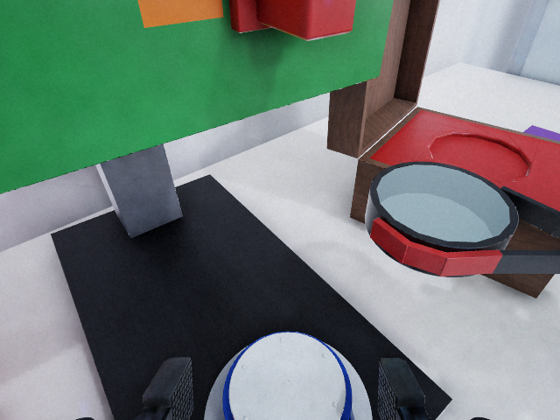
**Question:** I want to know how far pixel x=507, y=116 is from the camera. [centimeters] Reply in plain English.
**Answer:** Pixel x=507, y=116 is at a depth of 35.0 cm.

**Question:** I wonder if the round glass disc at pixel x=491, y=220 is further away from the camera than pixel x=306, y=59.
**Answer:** Yep

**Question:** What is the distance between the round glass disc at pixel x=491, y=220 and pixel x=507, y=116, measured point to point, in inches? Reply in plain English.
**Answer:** The real-world distance between the round glass disc at pixel x=491, y=220 and pixel x=507, y=116 is approximately 11.9 in.

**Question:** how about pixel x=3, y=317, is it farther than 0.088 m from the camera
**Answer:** Yep

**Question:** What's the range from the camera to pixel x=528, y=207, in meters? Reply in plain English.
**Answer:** Along the camera's viewing axis, pixel x=528, y=207 is 0.129 m out.

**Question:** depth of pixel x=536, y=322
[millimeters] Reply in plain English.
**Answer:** The distance from the camera to pixel x=536, y=322 is 165 mm.

